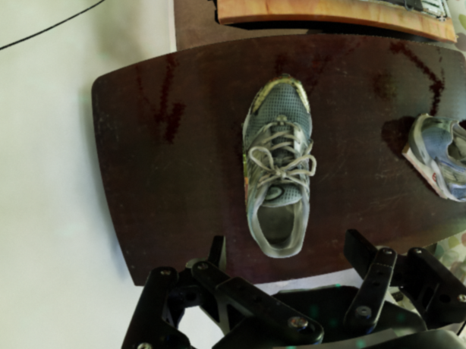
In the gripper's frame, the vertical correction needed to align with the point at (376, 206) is 5 centimetres down.
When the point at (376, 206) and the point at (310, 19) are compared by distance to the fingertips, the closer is the point at (376, 206).
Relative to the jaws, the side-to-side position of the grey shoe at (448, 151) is 38 centimetres right.
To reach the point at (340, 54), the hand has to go right.
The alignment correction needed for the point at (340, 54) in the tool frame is 15 centimetres right and 24 centimetres up.
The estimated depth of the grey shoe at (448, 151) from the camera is 34 centimetres.
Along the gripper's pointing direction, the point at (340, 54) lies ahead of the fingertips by 23 centimetres.
